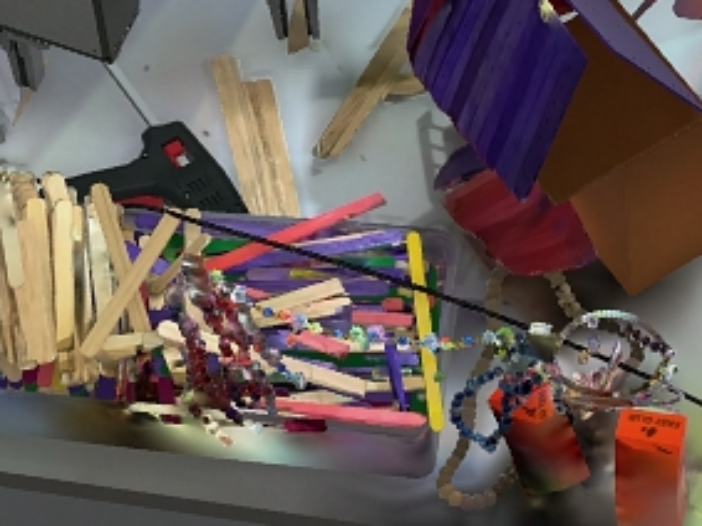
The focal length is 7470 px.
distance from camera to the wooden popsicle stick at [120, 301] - 4.48 metres.
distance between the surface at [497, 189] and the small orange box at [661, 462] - 0.23 metres.
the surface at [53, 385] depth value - 4.48 metres.
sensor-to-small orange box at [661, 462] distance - 4.41 metres.
